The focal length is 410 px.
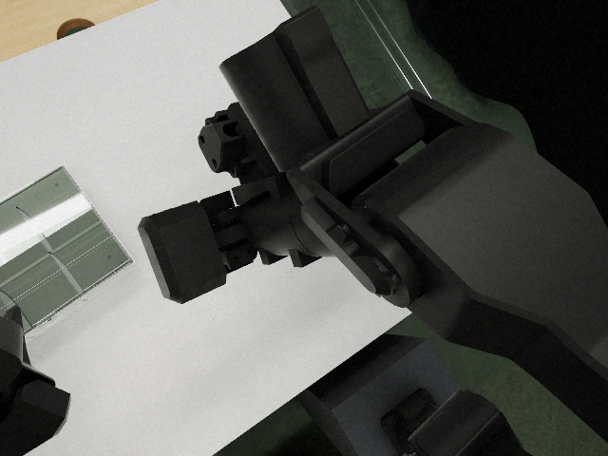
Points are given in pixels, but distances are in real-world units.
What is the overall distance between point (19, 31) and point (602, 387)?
25.02 inches

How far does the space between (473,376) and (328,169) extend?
3.693 feet

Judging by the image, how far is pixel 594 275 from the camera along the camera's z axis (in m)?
0.13

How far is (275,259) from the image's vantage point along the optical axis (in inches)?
11.48

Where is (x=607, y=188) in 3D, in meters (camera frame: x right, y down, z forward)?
(0.811, -0.105, 1.107)

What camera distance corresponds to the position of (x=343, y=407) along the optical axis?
446mm

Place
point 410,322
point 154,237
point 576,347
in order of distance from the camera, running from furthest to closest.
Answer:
point 410,322, point 154,237, point 576,347

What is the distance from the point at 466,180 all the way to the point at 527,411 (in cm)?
122.8

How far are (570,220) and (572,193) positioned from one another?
11 millimetres

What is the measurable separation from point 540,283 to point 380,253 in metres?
0.05

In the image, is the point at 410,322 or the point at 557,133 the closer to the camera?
the point at 410,322

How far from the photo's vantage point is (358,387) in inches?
18.16

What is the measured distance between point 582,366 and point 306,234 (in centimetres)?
14.2

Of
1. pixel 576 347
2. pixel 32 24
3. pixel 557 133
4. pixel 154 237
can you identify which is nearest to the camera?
pixel 576 347

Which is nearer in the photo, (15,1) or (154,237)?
(154,237)

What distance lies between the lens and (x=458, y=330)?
5.94 inches

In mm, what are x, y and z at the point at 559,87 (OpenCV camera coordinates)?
(719, -396, 1165)

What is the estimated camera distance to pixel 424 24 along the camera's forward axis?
1.26 meters

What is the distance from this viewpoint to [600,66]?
3.467ft

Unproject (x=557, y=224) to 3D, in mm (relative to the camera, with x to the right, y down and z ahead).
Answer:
(84, -1, 137)

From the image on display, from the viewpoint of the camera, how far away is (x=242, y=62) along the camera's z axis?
18.2cm

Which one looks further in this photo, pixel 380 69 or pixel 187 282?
pixel 380 69

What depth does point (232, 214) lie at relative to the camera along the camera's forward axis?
0.958 feet
